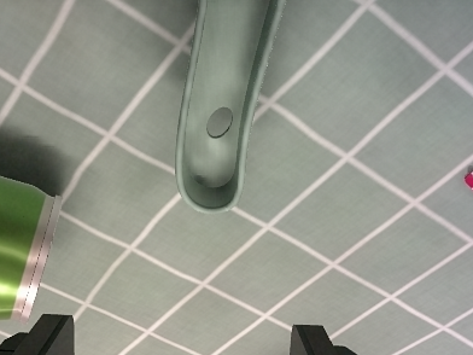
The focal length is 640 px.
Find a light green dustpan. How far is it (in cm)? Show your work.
Position in the image: (237, 77)
Endpoints: (183, 92), (255, 109)
Span in the image = √((255 − 183)² + (109 − 92)²) = 74 px
True span ≈ 2.2 cm
Distance from the camera = focal length × true span / span in the image = 640 × 2.2 / 74 = 19.0 cm
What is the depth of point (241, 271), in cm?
29.4
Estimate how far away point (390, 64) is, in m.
0.22
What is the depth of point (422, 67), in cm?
22.0
